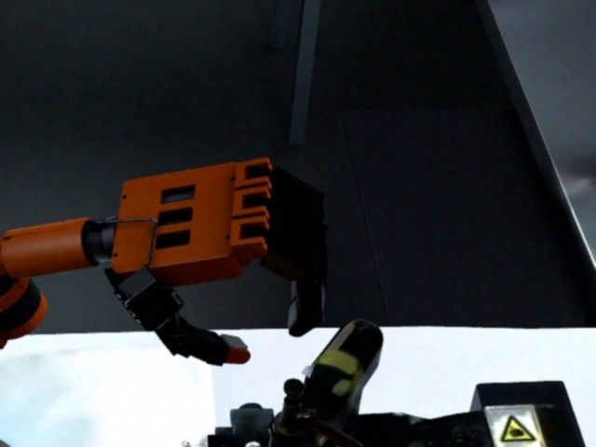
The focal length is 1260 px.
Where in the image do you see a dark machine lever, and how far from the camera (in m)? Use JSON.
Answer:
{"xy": [318, 424], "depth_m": 1.301}

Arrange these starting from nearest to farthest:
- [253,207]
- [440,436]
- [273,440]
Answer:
[253,207], [273,440], [440,436]

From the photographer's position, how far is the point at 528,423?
1543 mm

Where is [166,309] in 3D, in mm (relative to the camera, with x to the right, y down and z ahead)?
(-126, 82, 1205)

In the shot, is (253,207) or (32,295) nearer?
(253,207)

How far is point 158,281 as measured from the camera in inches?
47.21

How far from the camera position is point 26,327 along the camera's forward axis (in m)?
1.336

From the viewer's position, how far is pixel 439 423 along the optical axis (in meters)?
1.532

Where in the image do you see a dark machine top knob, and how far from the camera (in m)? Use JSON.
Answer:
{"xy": [292, 388], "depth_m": 1.262}

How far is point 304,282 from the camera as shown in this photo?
1216mm

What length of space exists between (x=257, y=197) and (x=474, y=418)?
49.5 centimetres

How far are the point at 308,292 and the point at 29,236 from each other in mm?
286

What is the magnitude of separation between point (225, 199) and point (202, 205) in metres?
0.024

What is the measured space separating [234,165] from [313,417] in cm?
27.1

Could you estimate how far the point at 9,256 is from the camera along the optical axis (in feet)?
4.137

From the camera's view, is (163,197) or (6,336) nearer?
(163,197)

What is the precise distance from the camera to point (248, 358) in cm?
127.8

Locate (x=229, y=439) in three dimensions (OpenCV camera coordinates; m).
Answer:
(-0.081, 0.254, 1.489)

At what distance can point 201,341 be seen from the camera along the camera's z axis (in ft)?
4.052
